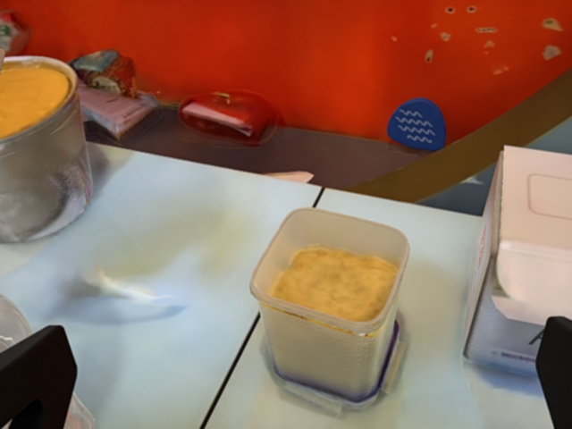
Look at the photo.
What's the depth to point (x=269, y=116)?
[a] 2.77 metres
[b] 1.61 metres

[b] 1.61 metres

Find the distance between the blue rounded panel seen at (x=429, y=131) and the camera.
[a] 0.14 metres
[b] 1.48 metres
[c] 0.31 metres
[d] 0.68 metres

[b] 1.48 metres

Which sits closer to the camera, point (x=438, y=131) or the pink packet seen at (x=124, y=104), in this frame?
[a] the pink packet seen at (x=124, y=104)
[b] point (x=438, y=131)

[b] point (x=438, y=131)

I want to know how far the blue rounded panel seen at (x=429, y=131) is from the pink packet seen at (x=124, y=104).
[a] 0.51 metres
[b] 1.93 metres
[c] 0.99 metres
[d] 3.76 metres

[c] 0.99 metres

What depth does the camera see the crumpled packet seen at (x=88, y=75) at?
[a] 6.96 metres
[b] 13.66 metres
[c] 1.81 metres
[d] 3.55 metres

[c] 1.81 metres

